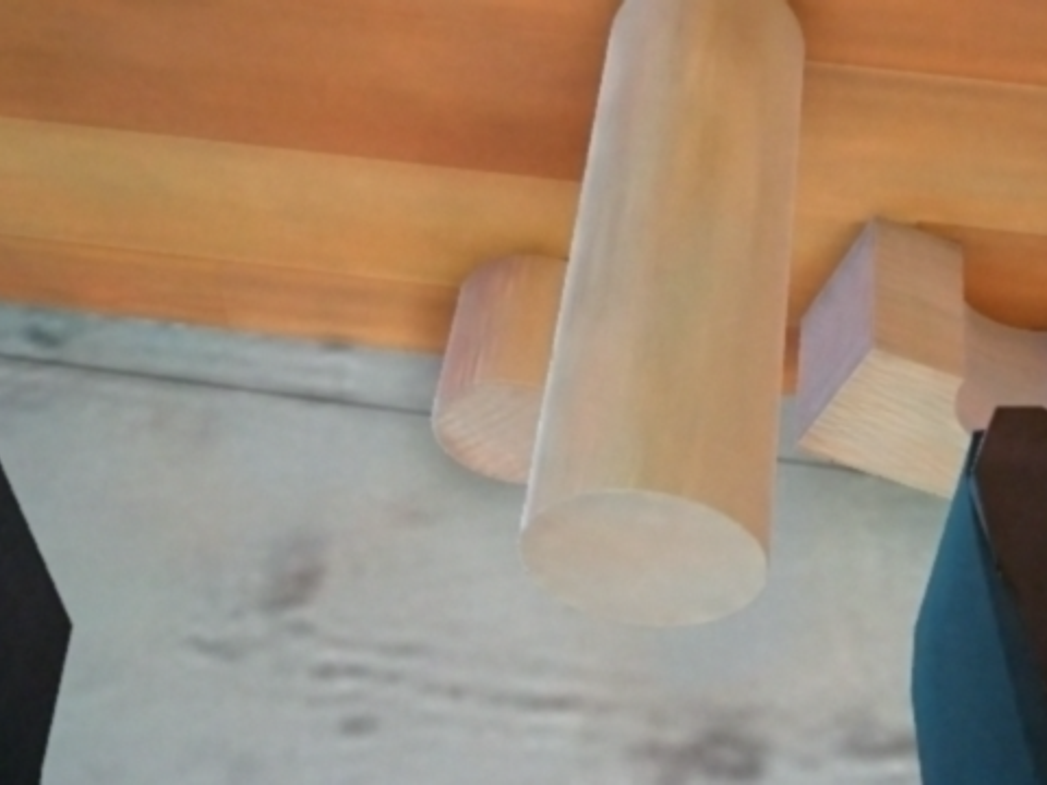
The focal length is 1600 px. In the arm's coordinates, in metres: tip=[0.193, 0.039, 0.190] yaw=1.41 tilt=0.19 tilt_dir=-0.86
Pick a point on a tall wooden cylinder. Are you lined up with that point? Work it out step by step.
Tall wooden cylinder: pixel (714, 232)
Spot straight below the gripper: above the picture
Error right in the picture ≈ 0.010 m
Error up in the picture ≈ -0.060 m
Picture right, in the arm's axes = (cos(yaw), sin(yaw)) = (cos(1.41), sin(1.41)) = (0.160, 0.987)
Picture up, in the arm's axes = (-sin(yaw), cos(yaw)) = (-0.987, 0.160)
Move = error right × picture right + error up × picture up = 0.010 × (0.160, 0.987) + (-0.060) × (-0.987, 0.160) = (0.061, 0.000) m
Target = tip + move = (0.193, 0.039) + (0.061, 0.000) = (0.254, 0.039) m
Distance to move = √(0.061² + 0.000²) = 0.061 m
Lined up (within 0.02 m)? 0.061 ≥ 0.02, so no
